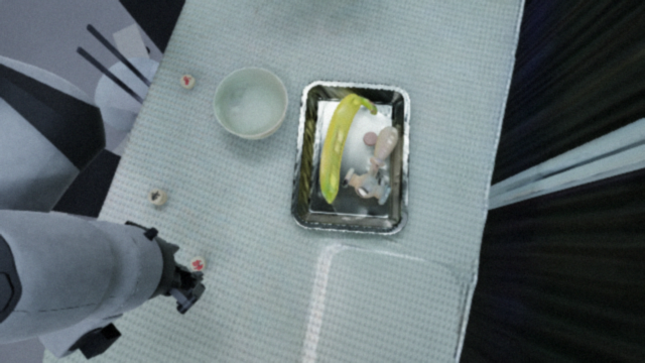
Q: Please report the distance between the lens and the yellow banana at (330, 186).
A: Around 0.573 m.
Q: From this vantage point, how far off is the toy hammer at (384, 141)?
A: Roughly 0.584 m from the viewpoint.
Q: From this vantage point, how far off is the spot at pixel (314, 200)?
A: Somewhere near 0.600 m.
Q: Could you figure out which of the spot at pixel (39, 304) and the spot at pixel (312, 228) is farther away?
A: The spot at pixel (312, 228) is farther.
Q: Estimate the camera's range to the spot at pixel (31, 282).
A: 0.209 m, roughly.
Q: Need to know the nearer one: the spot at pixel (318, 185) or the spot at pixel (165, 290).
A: The spot at pixel (165, 290) is nearer the lens.
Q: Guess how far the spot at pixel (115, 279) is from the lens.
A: Roughly 0.287 m from the viewpoint.
